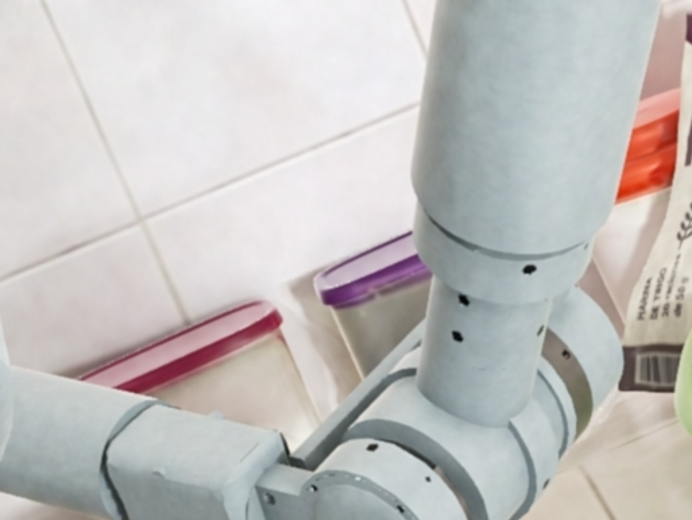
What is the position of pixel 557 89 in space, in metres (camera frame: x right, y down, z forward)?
(0.068, -0.055, 0.756)

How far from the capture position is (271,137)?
1.475 metres

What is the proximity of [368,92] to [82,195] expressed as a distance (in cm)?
18.7

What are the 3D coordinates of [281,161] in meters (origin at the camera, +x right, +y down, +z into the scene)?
(-0.040, -0.061, 1.477)

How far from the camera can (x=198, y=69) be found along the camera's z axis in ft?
4.808

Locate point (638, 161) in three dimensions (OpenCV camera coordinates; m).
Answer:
(0.169, -0.057, 1.361)

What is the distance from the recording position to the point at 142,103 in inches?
57.76

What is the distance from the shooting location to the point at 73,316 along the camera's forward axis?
1487 mm

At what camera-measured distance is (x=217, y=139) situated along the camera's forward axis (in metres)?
1.473

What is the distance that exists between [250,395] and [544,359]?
1.677 ft

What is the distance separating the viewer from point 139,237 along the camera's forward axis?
1.481 meters

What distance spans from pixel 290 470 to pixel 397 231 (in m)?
0.584

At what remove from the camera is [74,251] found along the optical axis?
1.480m

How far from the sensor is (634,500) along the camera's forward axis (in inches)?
47.76

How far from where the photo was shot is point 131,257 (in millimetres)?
1482
